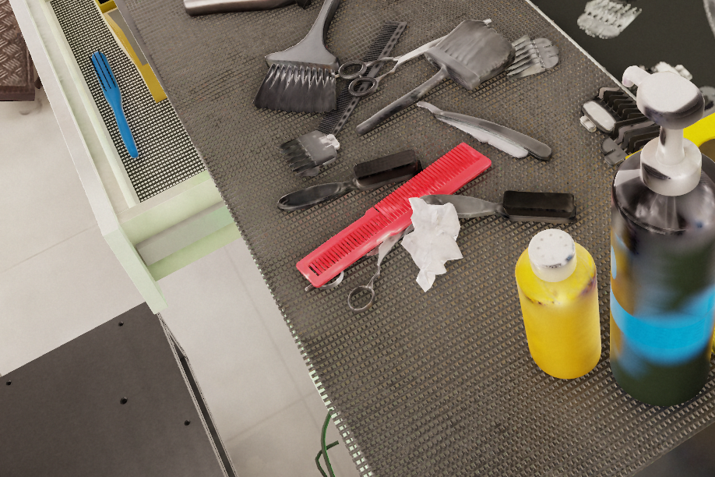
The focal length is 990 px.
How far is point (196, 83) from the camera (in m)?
1.096
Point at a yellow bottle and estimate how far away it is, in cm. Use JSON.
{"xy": [545, 316], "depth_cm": 70.5}
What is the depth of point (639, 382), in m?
0.728
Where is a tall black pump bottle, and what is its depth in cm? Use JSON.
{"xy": [649, 282], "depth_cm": 62.9}
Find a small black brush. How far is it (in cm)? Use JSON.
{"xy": [517, 201], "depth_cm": 87.2}
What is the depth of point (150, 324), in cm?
164.1
